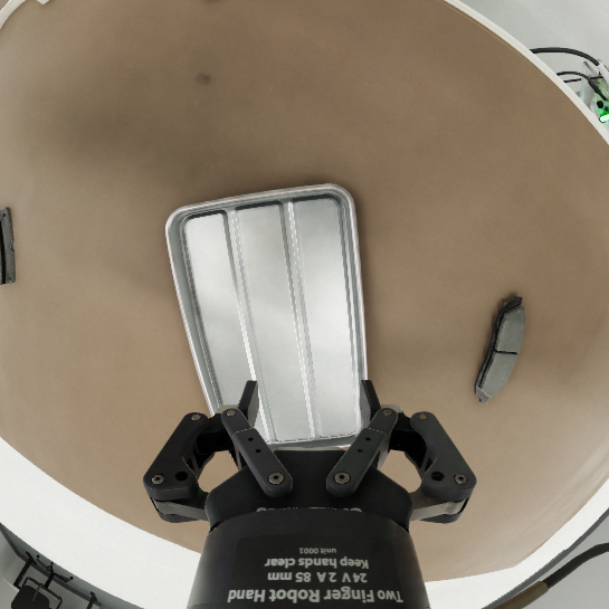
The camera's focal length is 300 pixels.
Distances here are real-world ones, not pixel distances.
The distance separating pixel [360, 123] and pixel [26, 156] is roughly 0.350 m.
Pixel [105, 81] lies at roughly 0.189 m from the camera.
The distance between the lens and pixel [143, 563] is 0.391 m.
Between pixel [304, 46] and pixel [193, 174], the distance is 0.147 m.
From where the picture was taken, pixel [304, 46] is about 0.190 m away.
